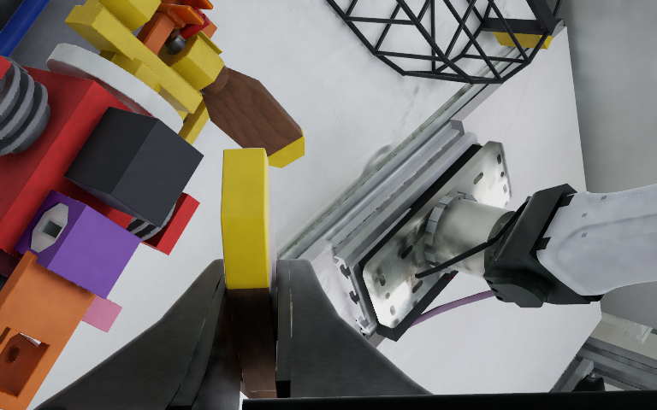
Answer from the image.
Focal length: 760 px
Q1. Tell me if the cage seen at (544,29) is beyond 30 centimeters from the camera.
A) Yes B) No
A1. A) Yes

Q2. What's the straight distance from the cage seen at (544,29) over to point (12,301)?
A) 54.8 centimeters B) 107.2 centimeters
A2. A) 54.8 centimeters

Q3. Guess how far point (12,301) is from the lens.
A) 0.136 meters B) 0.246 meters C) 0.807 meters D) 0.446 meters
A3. B) 0.246 meters

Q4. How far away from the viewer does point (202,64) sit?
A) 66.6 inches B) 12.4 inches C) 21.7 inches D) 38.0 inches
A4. B) 12.4 inches

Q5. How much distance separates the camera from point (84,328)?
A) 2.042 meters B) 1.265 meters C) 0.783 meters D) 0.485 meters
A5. D) 0.485 meters

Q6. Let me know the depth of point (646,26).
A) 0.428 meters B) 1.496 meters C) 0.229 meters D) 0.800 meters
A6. D) 0.800 meters

